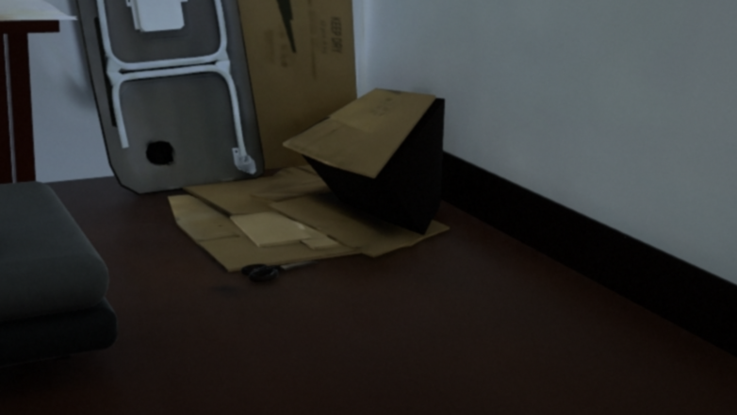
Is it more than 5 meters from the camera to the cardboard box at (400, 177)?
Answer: nope
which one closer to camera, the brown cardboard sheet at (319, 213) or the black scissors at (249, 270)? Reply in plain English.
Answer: Looking at the brown cardboard sheet at (319, 213) and the black scissors at (249, 270), what sits nearer the lens is the black scissors.
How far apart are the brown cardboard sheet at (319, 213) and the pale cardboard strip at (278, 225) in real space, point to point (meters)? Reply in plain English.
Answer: The segment joining the brown cardboard sheet at (319, 213) and the pale cardboard strip at (278, 225) has a length of 0.12 meters.
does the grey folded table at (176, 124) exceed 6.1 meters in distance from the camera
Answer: nope
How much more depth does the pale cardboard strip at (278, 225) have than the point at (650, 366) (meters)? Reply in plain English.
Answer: Compared with the point at (650, 366), the pale cardboard strip at (278, 225) is farther from the lens by 0.57 meters.
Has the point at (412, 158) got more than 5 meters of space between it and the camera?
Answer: nope
